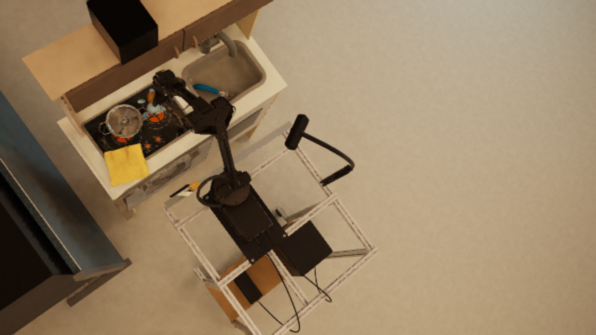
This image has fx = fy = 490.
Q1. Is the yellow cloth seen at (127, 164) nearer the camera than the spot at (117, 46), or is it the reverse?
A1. spot at (117, 46)

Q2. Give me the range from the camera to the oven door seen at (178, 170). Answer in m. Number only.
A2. 1.64

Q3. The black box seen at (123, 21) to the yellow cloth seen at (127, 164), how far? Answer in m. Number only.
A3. 0.55

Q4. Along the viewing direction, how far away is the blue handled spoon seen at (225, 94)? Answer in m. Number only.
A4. 1.65

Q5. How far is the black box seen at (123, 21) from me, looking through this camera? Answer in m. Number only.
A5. 1.00

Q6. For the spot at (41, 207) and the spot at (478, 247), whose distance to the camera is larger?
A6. spot at (478, 247)

